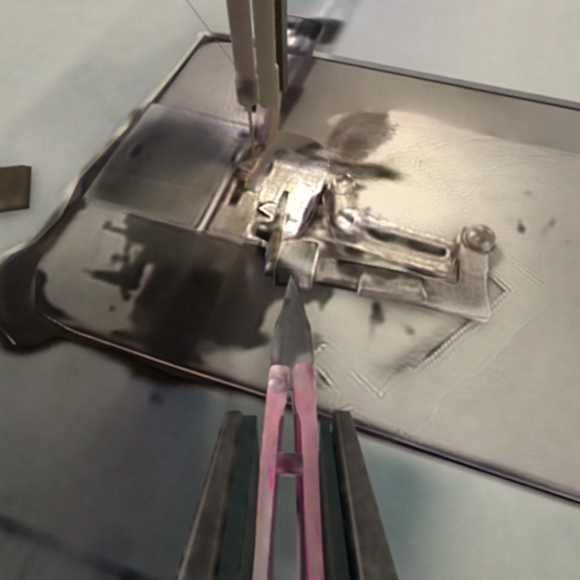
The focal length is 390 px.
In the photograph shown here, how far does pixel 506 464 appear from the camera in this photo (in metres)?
0.12

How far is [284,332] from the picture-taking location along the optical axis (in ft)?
0.39

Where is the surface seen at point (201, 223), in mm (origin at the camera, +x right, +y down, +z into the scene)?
(-36, -27, 157)

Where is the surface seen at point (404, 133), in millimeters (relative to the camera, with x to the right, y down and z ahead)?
(54, -73, 182)

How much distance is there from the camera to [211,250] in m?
0.15

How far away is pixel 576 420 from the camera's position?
0.402 ft

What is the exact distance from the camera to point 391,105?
0.19 meters

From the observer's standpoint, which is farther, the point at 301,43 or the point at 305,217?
the point at 301,43

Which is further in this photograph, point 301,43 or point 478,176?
point 301,43

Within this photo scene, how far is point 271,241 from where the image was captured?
14.5 centimetres

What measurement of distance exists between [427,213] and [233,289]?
0.09 metres

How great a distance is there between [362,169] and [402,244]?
43 millimetres

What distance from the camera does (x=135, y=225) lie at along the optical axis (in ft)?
0.52

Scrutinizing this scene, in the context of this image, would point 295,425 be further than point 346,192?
No

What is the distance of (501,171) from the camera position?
17.1 cm

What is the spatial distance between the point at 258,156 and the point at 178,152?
42 mm

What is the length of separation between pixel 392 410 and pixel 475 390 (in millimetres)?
29
